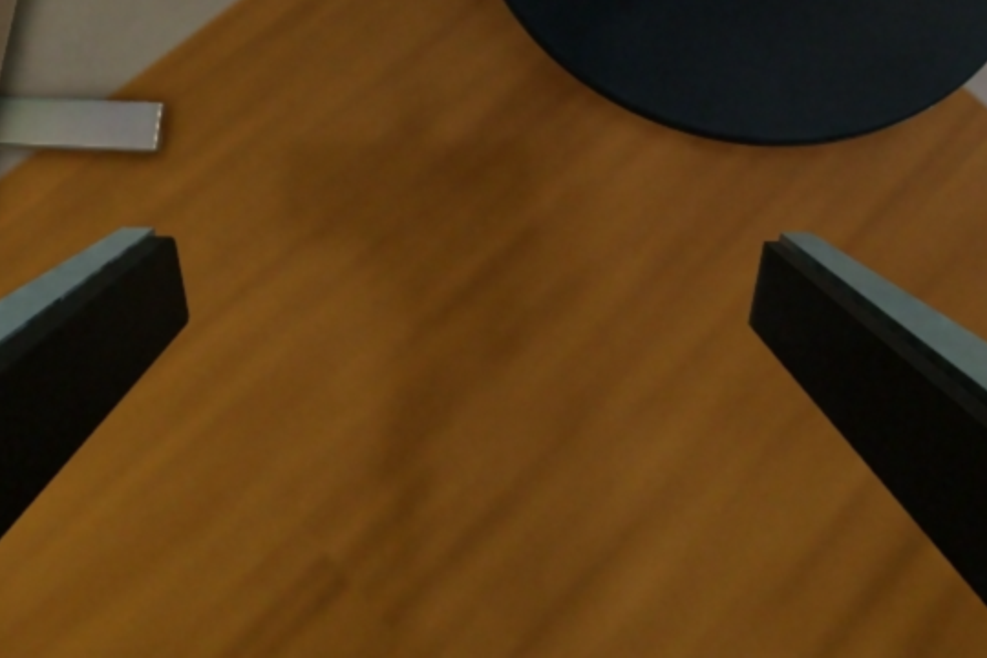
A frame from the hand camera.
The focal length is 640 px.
Prompt: Measure how far the spot at pixel column 212, row 273 is from the gripper's fingertips.
Response: 42.3 cm

Prompt: how far till the fingertips are even with the spot at pixel column 549, row 479
Response: 26.4 cm

Prompt: Which direction along each gripper axis, and how far, to get the fingertips on the spot at pixel column 421, row 300?
Response: left 3.7 cm, down 16.6 cm and forward 33.7 cm

